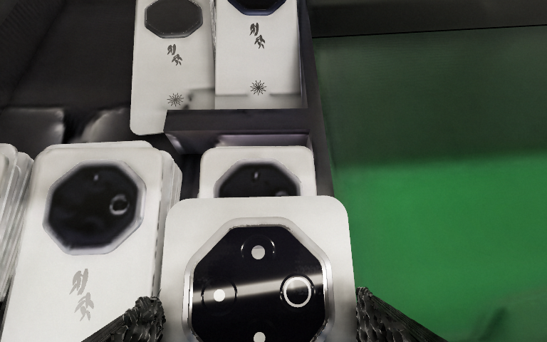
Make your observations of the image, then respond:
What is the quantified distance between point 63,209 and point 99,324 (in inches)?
2.70

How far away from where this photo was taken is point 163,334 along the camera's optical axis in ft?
0.289

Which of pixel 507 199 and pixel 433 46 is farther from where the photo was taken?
pixel 433 46

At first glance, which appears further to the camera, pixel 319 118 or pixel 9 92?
pixel 9 92

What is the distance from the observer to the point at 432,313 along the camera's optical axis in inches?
6.76

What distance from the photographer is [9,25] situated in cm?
22.7

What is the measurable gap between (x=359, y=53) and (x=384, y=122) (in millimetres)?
96

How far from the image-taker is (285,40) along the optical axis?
0.725ft

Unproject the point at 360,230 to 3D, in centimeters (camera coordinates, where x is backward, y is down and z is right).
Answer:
(-19.5, 4.8, 7.0)

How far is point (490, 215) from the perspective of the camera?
202 millimetres

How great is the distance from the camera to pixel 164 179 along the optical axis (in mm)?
168

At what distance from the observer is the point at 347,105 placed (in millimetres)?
247

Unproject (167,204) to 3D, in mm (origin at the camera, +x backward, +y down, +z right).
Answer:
(-162, 23, -72)

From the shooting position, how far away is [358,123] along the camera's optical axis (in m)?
0.238

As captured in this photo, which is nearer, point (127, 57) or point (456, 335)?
point (456, 335)

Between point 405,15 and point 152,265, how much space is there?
0.384 meters

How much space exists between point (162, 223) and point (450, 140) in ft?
0.858

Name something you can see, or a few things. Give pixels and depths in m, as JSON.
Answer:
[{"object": "white phone back cover", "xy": [316, 228], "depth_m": 0.100}]
